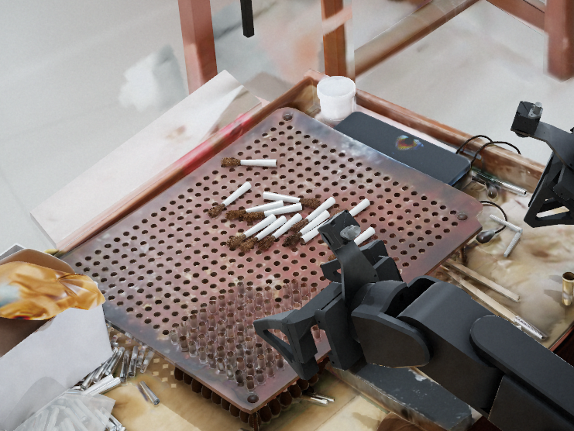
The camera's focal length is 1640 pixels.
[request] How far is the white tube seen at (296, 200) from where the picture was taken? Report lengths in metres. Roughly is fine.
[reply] ~1.8 meters
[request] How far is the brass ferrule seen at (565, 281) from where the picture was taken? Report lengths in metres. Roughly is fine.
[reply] ~1.7 meters
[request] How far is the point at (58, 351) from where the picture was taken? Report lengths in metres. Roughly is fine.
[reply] ~1.7 meters
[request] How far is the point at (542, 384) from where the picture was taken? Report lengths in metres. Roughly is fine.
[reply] ~1.4 meters
